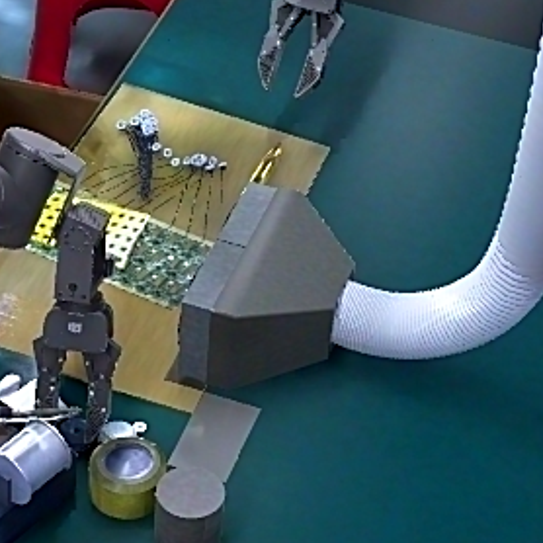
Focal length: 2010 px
**Which is the far one, pixel (317, 165) or the fume extractor at pixel (260, 284)?**
Probably pixel (317, 165).

**Tell me whether pixel (270, 299) is closer to the camera than pixel (475, 88).**
Yes.

**Pixel (137, 499) vs the green circuit board panel at pixel (155, 243), which is nearer the lens?**
Closer: pixel (137, 499)

**How far from the fume extractor at pixel (260, 284) is pixel (317, 165)?**
0.42 m or so.

**What's the camera depth reading for pixel (260, 260)?**
About 2.48 m from the camera.

